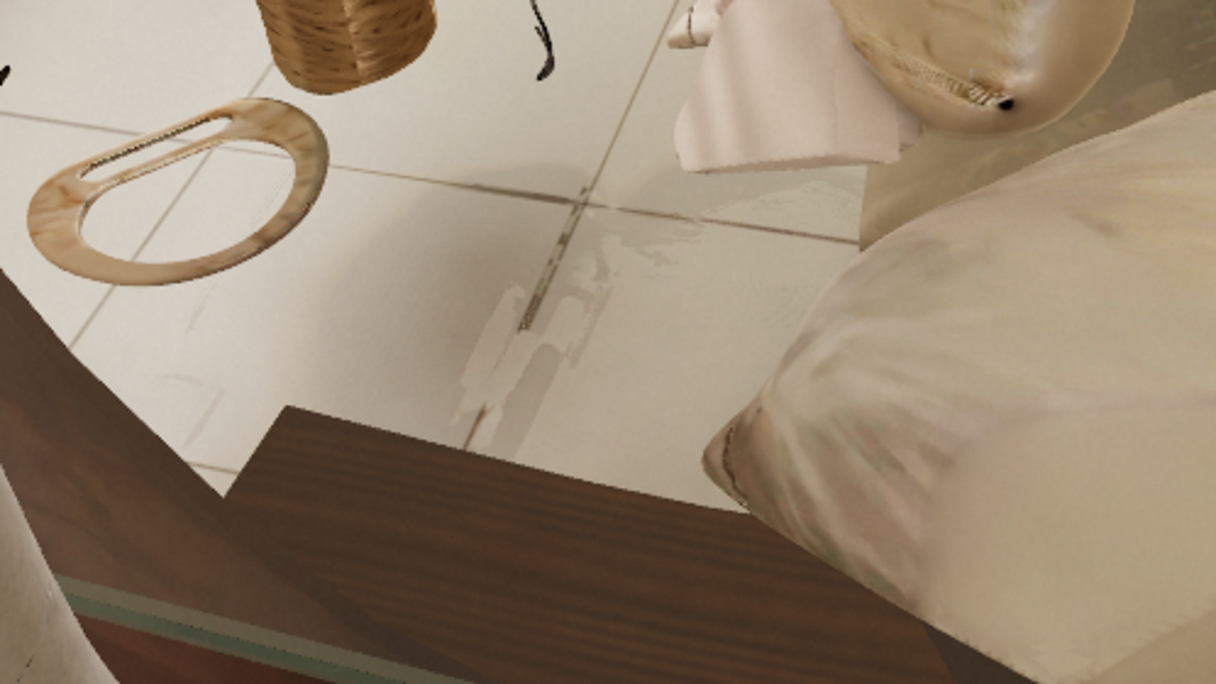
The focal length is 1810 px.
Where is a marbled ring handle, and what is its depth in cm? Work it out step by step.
Location: (59, 196)
Edges: (43, 258), (326, 145)
Size in pixels = sqrt((326 - 43)**2 + (258 - 145)**2) = 305 px
Actual size ~ 16.1 cm
Depth = focal length * actual size / size in pixels = 1810 * 16.1 / 305 = 95.5 cm
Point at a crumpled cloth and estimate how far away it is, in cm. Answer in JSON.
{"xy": [758, 89], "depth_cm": 97.6}
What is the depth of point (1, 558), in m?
0.565
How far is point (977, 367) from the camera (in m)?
0.731
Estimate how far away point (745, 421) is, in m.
0.799
